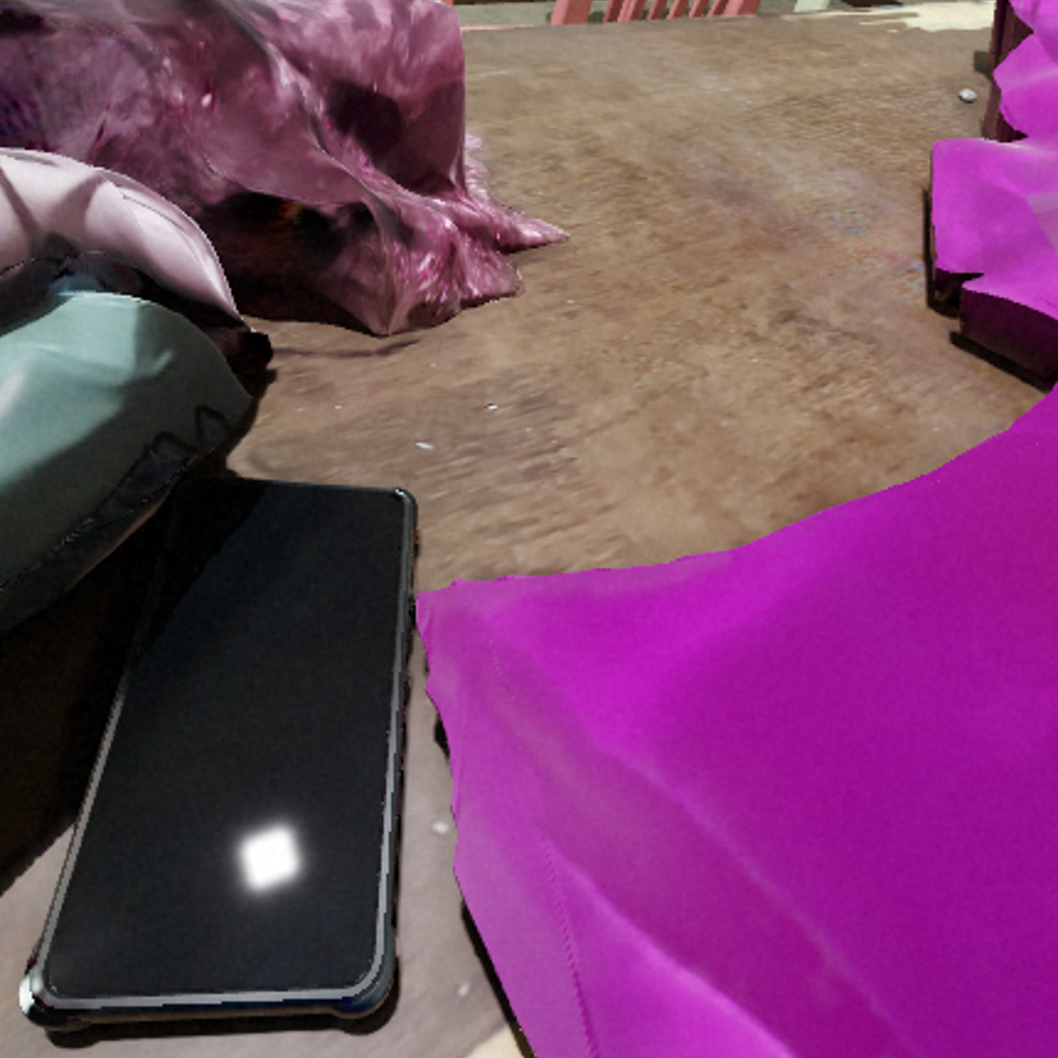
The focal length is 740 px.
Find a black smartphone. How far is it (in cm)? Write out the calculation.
Location: (262, 744)
Endpoints: (205, 1018), (233, 477)
Size in pixels = √((233 - 205)² + (1018 - 477)²) = 542 px
Real size ≈ 16.1 cm
Distance = focal length × real size / size in pixels = 740 × 16.1 / 542 = 22.0 cm
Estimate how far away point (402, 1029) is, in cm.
18.4
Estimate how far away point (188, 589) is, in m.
0.231
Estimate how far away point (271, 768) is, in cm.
20.2
